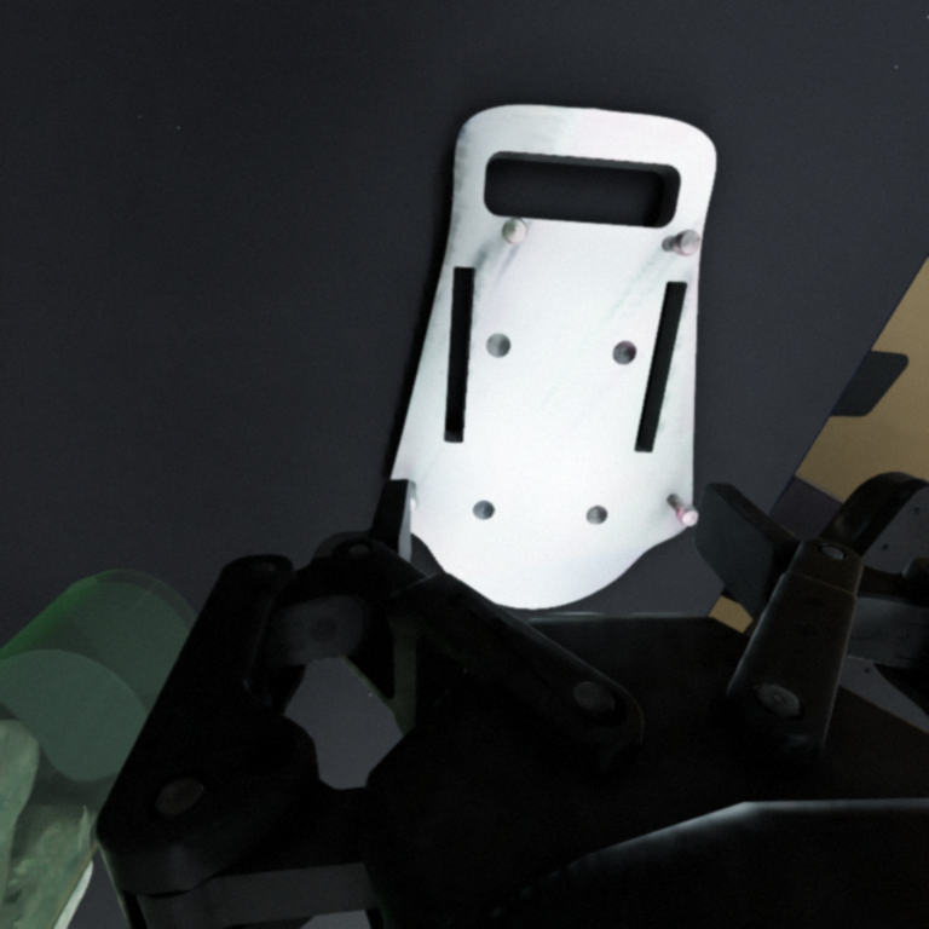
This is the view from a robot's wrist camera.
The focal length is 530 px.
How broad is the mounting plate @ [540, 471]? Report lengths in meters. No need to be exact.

0.15

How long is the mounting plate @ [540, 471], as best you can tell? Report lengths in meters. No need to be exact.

0.28

